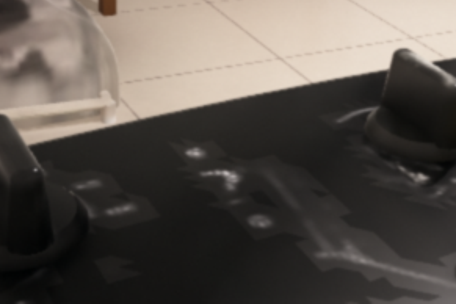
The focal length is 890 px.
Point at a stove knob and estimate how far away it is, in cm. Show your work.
Position in the image: (16, 220)
Edge pixels: (24, 141), (24, 269)
Span in pixels = 269 - 141 = 128 px
Actual span ≈ 3.5 cm
Distance from the camera = focal length · actual span / span in pixels = 890 · 3.5 / 128 = 24.3 cm
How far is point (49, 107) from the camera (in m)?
2.08
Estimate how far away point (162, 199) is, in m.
0.28
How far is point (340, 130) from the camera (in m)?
0.34
